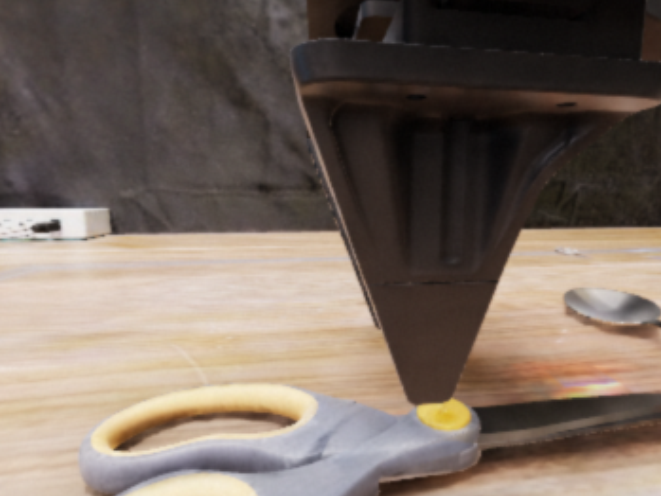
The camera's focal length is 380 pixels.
- how far apart the spoon at [612, 303] and the scissors at [321, 489]
No need to be exact.
- 0.24 m
- distance from camera to the scissors at [321, 489]? No need to be exact.
- 0.09 m
- Tell me how far into the scene point [349, 137] sits, measured from the camera. No need to be exact.
- 0.06 m
- Pick the nearer of the spoon at [612, 303] and point [499, 99].
- point [499, 99]
- Would you say point [285, 430] lies more than 0.066 m from where the camera is?
- yes
